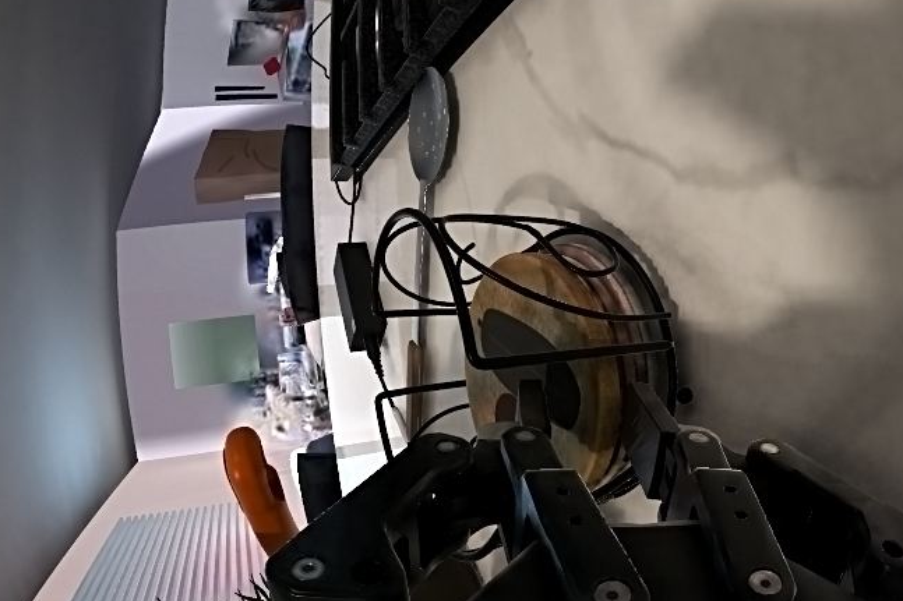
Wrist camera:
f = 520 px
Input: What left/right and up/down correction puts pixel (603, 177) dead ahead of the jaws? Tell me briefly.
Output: You point straight at pixel (603, 177) after moving 1.6 cm to the right and 7.5 cm up.
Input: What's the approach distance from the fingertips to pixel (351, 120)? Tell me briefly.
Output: For the fingertips to be even with pixel (351, 120), the arm must advance 34.5 cm.
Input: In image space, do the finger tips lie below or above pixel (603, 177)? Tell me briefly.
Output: The finger tips appear below pixel (603, 177) in the photo.
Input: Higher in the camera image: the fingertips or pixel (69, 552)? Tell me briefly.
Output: In the camera image, the fingertips appear higher than pixel (69, 552).
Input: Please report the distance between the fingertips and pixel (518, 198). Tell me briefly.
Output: The separation between the fingertips and pixel (518, 198) measures 13.5 cm.
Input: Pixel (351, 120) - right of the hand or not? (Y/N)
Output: N
